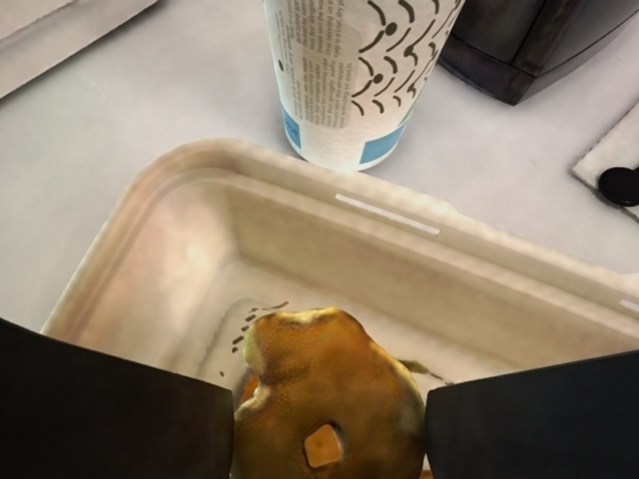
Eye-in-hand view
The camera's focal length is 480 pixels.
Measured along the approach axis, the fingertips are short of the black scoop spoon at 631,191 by 15.3 centimetres.
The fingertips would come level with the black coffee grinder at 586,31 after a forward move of 18.2 centimetres.
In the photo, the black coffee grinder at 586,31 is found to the right of the gripper.
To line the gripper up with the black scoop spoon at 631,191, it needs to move 15.0 centimetres to the right.
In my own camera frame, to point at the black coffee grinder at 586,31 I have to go up.
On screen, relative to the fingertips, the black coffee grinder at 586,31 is higher.
